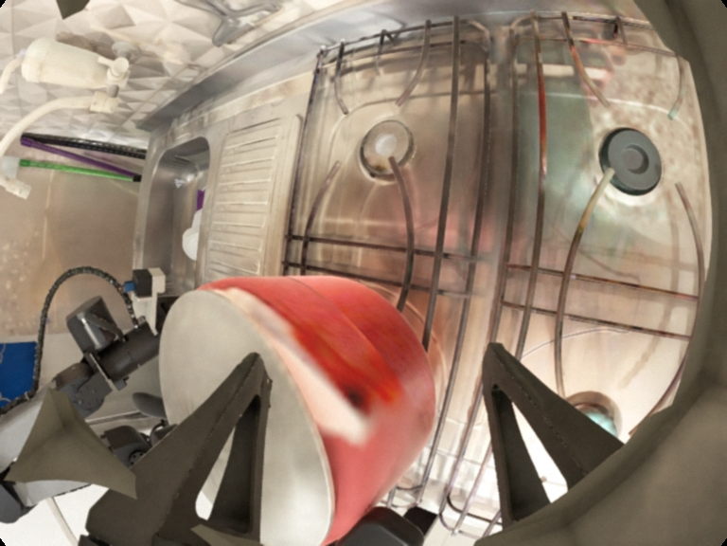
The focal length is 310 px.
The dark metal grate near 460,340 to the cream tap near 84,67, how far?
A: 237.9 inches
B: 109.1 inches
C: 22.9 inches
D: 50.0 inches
C
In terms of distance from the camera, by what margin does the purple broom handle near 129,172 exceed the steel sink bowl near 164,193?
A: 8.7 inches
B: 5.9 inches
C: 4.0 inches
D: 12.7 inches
B
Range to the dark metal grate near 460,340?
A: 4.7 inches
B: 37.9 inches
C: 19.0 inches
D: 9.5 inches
D
